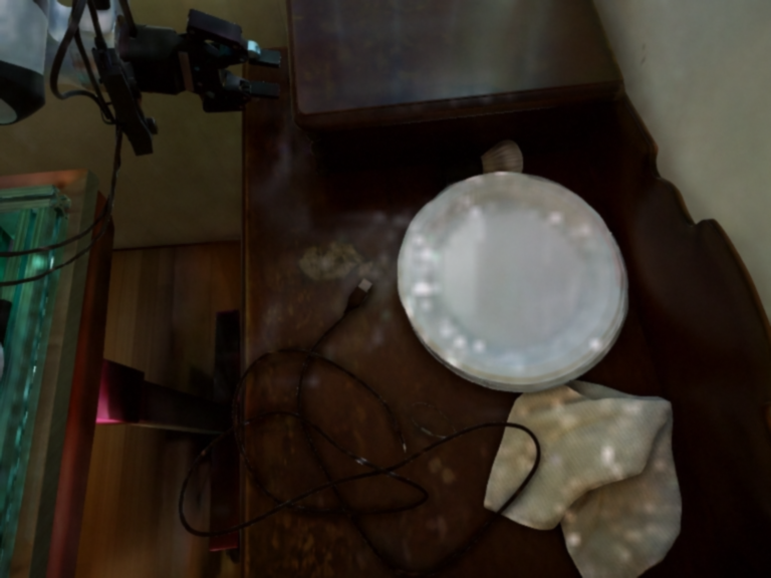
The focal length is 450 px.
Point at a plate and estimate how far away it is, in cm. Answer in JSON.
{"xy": [484, 310], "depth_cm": 51.4}
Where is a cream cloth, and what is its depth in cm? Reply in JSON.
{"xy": [621, 442], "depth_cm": 43.6}
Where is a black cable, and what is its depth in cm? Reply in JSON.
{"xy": [364, 284], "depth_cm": 54.2}
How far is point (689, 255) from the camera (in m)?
0.431
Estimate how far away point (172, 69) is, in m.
0.537
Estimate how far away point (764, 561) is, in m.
0.381
